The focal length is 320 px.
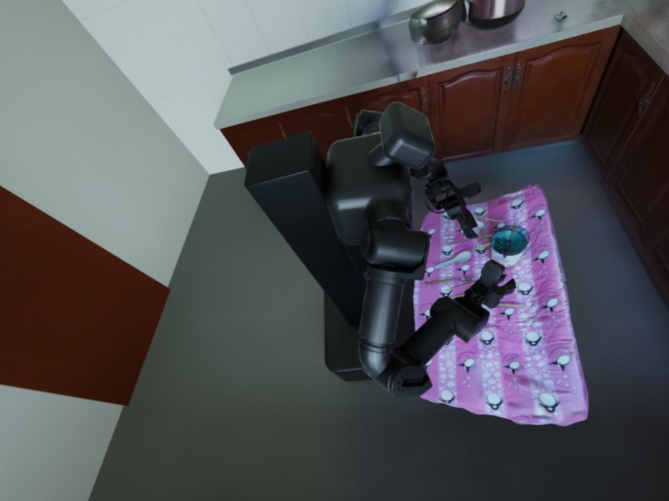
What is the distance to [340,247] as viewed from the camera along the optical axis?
100.4 centimetres

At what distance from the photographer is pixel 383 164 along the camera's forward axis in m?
0.780

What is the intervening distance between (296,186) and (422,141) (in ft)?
1.012

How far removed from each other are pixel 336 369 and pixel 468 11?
1.949 m

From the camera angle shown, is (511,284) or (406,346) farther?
(511,284)

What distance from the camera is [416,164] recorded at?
71.8 cm

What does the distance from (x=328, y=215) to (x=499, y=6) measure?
1533mm

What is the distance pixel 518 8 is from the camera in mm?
1562

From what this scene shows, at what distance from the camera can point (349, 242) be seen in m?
0.892

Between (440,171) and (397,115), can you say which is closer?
(397,115)

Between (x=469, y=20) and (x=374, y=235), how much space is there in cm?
168.2

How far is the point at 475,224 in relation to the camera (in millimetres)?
1290

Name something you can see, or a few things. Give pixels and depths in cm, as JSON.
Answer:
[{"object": "pot", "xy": [446, 19], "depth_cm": 164.7}]

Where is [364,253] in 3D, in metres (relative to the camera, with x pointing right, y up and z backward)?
(0.068, -0.007, -0.705)

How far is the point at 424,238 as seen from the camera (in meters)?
0.707

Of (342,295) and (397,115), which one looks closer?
(397,115)

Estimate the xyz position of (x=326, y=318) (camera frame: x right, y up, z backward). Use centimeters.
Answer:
(-4.3, -35.2, -164.8)

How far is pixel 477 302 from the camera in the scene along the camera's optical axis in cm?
91.0
